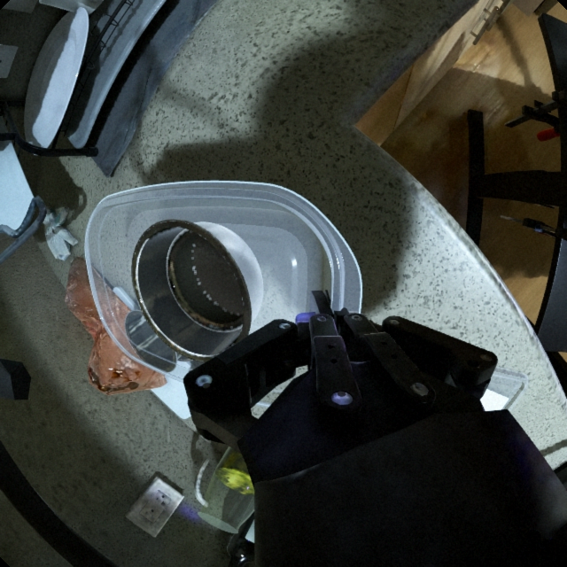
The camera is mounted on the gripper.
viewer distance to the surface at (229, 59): 255 millimetres
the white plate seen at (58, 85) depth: 248 millimetres
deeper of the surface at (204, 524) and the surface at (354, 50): the surface at (204, 524)
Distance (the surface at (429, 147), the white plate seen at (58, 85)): 1183 millimetres
